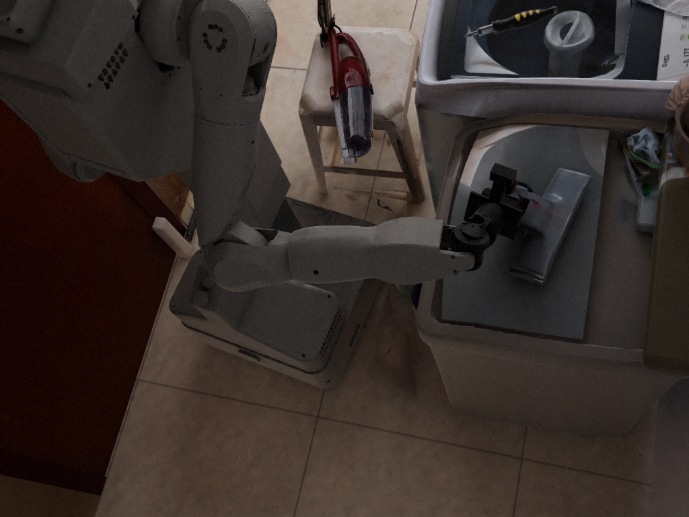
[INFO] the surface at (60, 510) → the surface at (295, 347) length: 0.85m.
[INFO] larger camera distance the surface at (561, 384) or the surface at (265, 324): The surface at (265, 324).
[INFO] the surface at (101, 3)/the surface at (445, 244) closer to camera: The surface at (101, 3).
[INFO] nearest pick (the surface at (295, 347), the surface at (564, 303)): The surface at (564, 303).
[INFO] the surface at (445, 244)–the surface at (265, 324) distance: 0.83m.
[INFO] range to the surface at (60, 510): 2.27m.
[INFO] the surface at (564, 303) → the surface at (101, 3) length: 0.98m.
